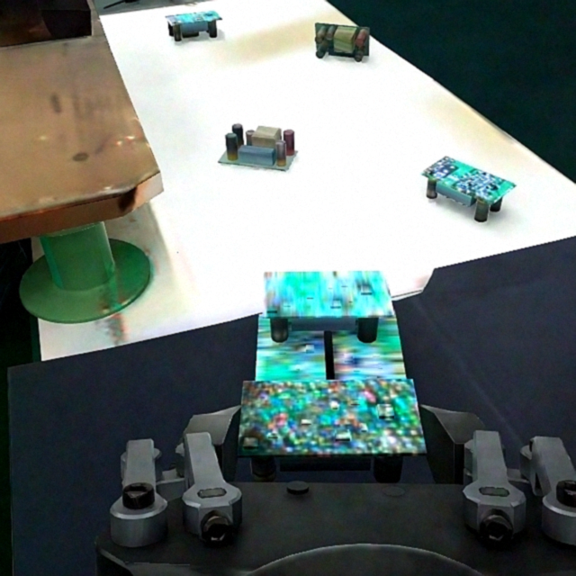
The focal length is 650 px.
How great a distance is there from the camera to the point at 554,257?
1.325 feet

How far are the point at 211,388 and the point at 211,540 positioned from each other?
0.22m

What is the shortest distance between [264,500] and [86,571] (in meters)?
0.17

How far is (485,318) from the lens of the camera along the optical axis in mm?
364

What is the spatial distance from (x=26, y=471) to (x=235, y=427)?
0.14 m

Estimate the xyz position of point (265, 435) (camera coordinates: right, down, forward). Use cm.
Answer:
(-0.8, 4.9, 21.4)

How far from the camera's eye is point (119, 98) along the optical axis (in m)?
0.45

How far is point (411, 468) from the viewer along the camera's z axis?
29.2 cm

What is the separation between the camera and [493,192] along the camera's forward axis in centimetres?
46.0

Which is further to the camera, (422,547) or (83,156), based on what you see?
(83,156)

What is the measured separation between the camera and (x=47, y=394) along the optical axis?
0.33 meters

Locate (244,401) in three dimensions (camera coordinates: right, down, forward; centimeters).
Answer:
(-1.5, 4.0, 22.6)

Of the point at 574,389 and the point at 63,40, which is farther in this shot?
the point at 63,40

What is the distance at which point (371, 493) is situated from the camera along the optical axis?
0.440 feet

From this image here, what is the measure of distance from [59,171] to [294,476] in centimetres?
22.1

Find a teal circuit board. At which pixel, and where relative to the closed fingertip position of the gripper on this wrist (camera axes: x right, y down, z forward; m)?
[349,423], offset (0.006, 0.001, -0.015)

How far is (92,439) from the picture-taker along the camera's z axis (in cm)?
30.8

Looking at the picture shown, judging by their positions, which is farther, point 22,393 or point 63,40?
point 63,40
